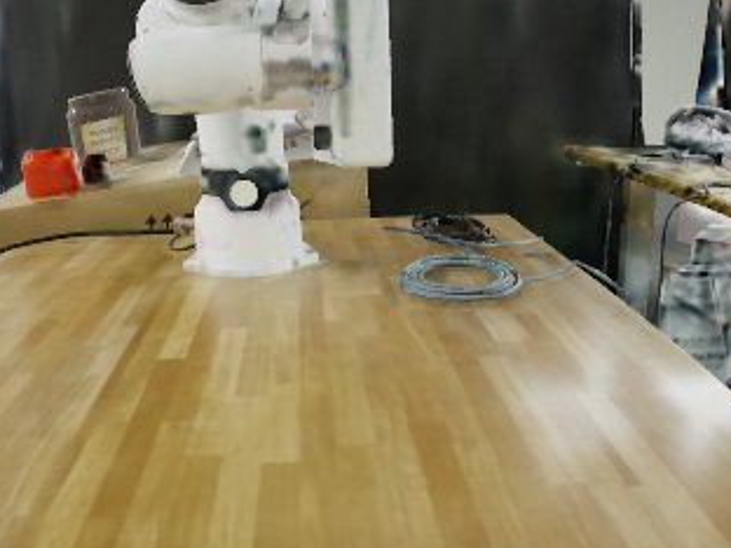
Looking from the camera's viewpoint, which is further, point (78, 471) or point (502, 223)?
point (502, 223)

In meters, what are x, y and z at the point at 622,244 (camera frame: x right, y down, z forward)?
(0.705, -0.090, 1.879)

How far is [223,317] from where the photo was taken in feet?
2.503

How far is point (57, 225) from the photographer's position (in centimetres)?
128.9

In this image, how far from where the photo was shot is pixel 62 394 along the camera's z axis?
1.883 feet

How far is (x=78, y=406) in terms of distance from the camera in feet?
1.810

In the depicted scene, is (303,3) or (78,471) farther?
(303,3)

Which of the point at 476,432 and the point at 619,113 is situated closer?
the point at 476,432

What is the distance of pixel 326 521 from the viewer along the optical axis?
40.2cm

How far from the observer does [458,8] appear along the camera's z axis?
69.34 inches

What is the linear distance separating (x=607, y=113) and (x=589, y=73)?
116 mm

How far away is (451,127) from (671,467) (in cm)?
147.8

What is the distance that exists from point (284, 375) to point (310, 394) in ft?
0.151

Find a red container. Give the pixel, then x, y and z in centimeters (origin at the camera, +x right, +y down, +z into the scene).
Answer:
(57,167), at (-57.2, -21.1, 124.5)

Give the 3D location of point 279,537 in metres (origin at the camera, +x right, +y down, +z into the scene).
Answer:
(-0.047, 0.151, 0.386)

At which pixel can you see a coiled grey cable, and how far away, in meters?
(474,293), 0.802 meters

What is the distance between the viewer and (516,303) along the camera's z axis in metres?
0.792

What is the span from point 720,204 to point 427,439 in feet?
2.500

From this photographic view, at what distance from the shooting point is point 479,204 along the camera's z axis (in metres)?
1.902
